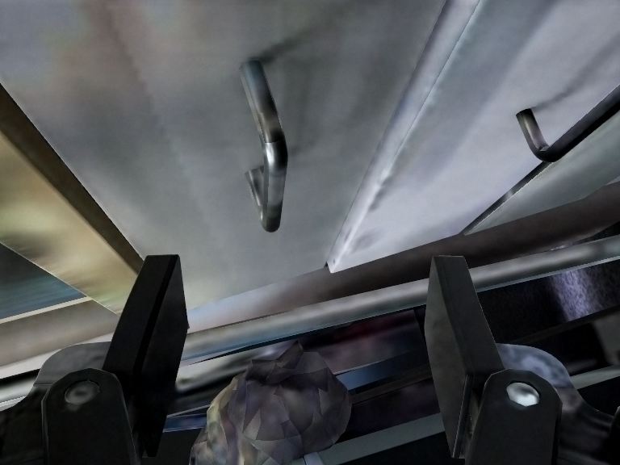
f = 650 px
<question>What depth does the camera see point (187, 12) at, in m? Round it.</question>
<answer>0.18 meters</answer>
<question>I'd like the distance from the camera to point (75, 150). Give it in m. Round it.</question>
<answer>0.23 meters</answer>
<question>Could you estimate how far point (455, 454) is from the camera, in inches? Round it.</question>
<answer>5 inches</answer>
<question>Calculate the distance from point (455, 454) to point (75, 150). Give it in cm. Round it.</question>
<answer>18 centimeters</answer>
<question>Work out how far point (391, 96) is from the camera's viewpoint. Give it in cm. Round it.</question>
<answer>28 centimeters</answer>
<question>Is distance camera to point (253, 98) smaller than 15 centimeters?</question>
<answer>Nope</answer>
